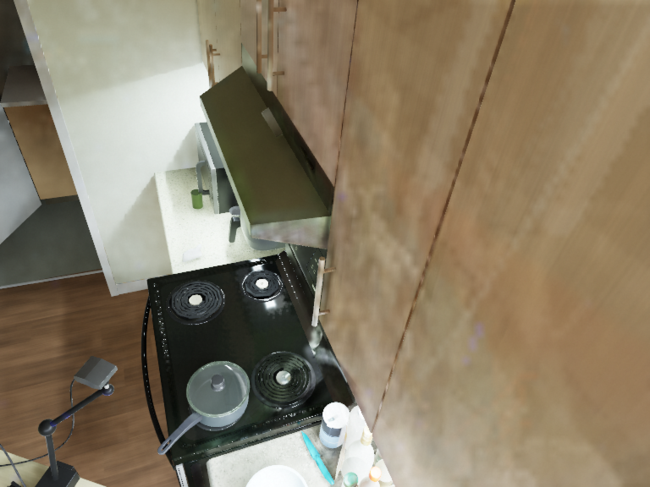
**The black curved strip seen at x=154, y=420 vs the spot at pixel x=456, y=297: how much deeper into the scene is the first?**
about 3.1 ft

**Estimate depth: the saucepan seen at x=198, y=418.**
about 4.5 ft

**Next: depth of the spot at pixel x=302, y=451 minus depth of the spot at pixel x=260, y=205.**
about 1.6 ft

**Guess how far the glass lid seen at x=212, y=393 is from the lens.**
about 4.6 ft

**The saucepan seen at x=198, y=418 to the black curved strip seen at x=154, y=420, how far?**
about 0.7 ft

